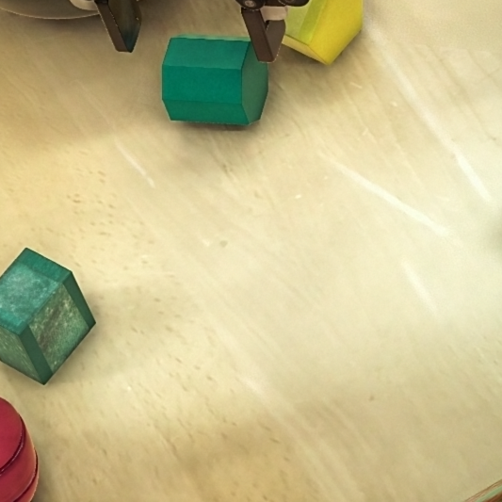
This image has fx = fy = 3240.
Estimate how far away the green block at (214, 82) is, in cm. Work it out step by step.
True size ≈ 3.9 cm
Endpoints: (213, 123), (217, 34)
Apparent size = √((217 − 213)² + (123 − 34)²) = 89 px
Distance from the camera = focal length × true size / apparent size = 3240 × 3.9 / 89 = 142.0 cm
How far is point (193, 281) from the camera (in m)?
1.385
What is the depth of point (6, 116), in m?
1.470
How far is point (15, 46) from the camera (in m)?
1.494
